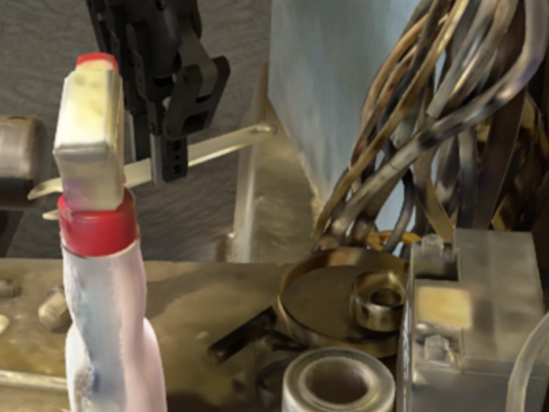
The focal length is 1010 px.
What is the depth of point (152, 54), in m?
0.555
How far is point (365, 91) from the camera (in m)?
1.499
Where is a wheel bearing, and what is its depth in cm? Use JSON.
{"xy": [316, 399], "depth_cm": 57.7}
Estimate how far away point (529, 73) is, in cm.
61.5
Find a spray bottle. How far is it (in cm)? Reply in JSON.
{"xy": [105, 258], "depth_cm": 43.6}
